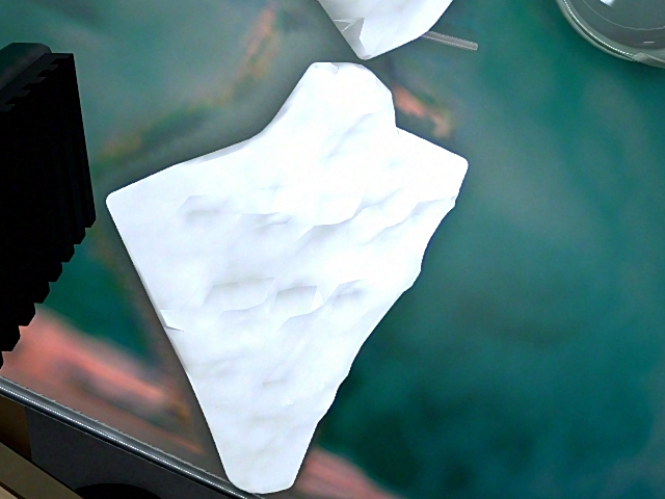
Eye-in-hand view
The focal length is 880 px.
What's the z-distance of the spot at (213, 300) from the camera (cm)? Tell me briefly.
It's 23.0 centimeters away.
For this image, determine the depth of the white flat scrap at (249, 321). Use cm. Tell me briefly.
It's 23.5 centimeters away.
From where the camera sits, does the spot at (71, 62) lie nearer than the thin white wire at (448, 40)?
yes
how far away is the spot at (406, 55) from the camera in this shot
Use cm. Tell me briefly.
That's 24.1 centimeters.
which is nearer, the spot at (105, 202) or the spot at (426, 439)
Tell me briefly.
The closer one is the spot at (105, 202).
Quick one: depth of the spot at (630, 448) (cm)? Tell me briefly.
31.5 centimeters from the camera.
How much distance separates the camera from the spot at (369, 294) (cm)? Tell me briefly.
24.6 centimeters, roughly.
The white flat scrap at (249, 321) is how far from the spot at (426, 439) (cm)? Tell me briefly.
Somewhere around 8.1 centimeters.
